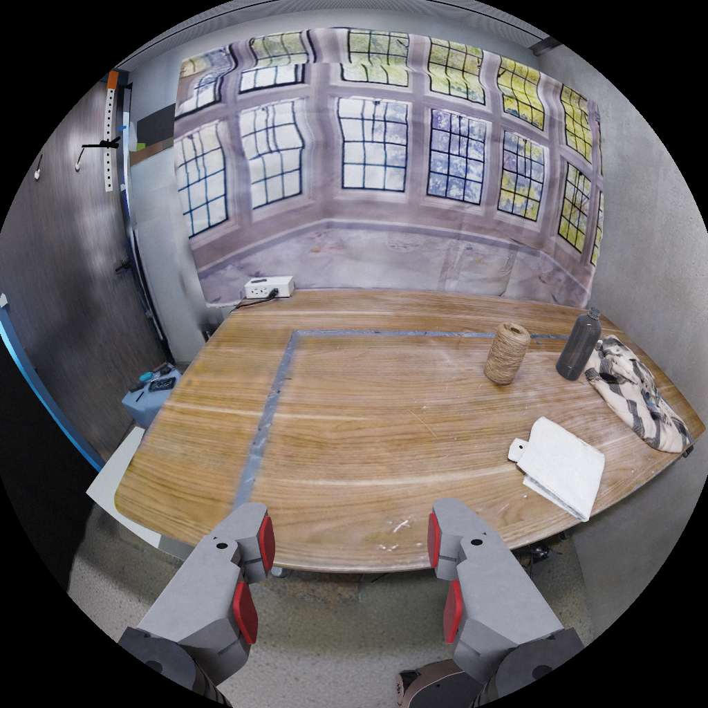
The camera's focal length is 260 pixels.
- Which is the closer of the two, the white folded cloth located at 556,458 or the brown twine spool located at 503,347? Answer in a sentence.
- The white folded cloth located at 556,458 and the brown twine spool located at 503,347 differ in depth, and the closer of them is the white folded cloth.
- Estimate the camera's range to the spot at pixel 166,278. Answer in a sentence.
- The camera is separated from the spot at pixel 166,278 by 143.8 cm.
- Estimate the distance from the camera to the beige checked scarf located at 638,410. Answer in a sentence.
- From where the picture was taken, the beige checked scarf located at 638,410 is about 31.4 cm away.
